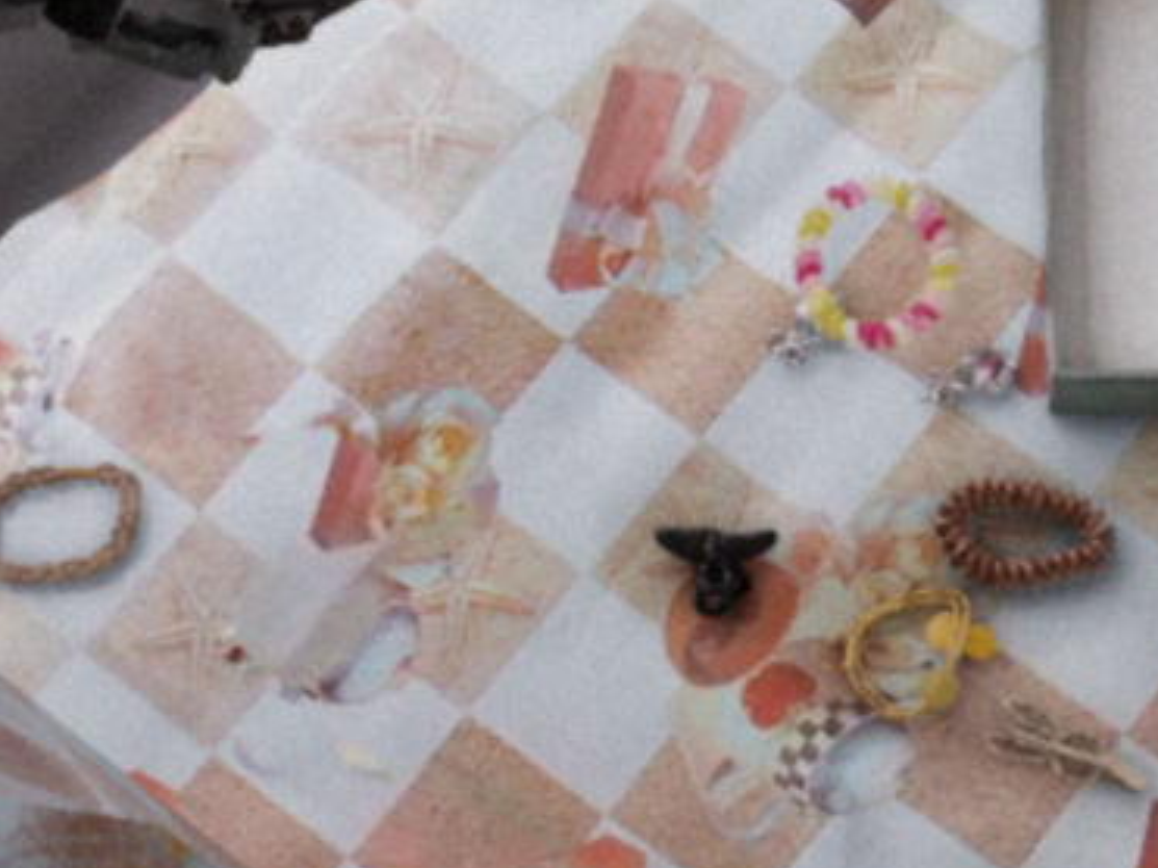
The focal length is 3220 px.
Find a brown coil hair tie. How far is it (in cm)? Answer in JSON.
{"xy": [1003, 576], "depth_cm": 117.4}
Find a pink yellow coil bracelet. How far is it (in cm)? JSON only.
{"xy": [809, 257], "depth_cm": 121.7}
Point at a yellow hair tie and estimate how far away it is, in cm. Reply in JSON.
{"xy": [941, 629], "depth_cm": 117.5}
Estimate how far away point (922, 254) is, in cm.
123.3
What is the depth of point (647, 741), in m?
1.166
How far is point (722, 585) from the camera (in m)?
1.169
